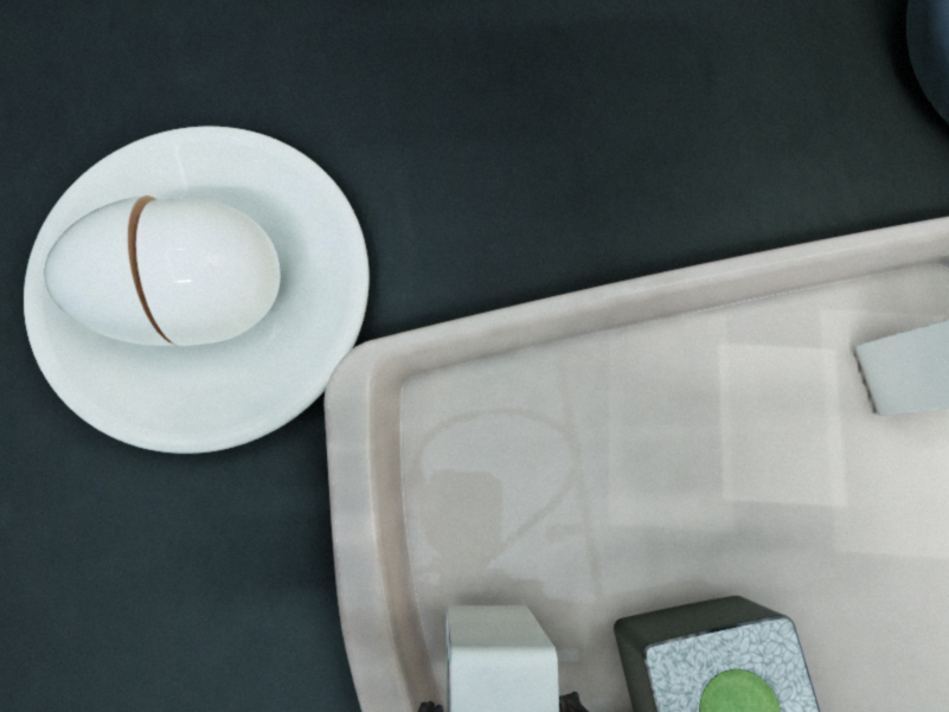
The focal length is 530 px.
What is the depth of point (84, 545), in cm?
15.2
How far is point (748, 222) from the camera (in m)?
0.170
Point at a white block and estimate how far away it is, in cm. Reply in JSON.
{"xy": [948, 374], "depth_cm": 13.2}
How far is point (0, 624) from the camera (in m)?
0.148
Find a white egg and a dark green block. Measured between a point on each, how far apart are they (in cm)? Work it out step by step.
White egg: pixel (186, 241), depth ≈ 12.6 cm
Dark green block: pixel (745, 660), depth ≈ 12.5 cm
Offset in the image plane ≈ 16.4 cm
Depth offset = 12.6 − 12.5 = 0.1 cm
Distance = √(offset in the image plane² + depth offset²) = √(16.4² + 0.1²) = 16.4 cm
